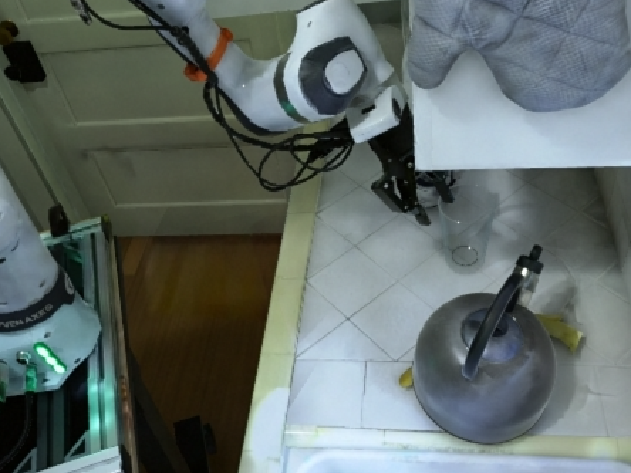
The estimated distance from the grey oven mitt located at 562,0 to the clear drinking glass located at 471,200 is 53.9 cm.
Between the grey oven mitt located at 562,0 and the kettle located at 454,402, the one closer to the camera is the grey oven mitt.
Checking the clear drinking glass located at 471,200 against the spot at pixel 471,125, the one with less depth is the spot at pixel 471,125.
